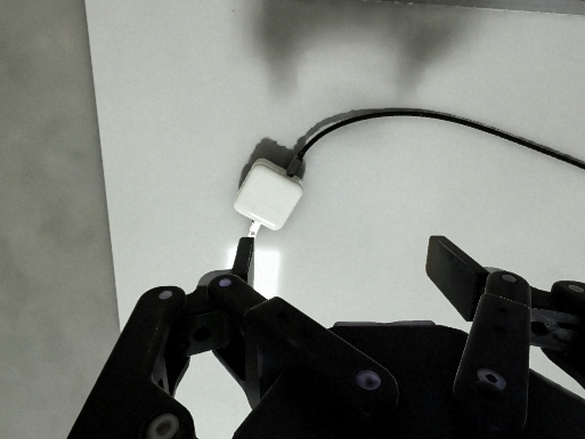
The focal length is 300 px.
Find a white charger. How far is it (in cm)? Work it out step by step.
Position in the image: (268, 197)
Edges: (240, 188), (289, 215)
Apparent size = √((289 − 240)² + (215 − 188)²) = 56 px
True size ≈ 4.4 cm
Distance = focal length × true size / apparent size = 300 × 4.4 / 56 = 23.6 cm
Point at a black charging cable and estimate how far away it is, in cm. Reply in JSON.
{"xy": [439, 115], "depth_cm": 24.8}
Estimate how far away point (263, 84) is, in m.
0.243
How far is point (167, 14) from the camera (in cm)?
22.7
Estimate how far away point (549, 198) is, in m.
0.274
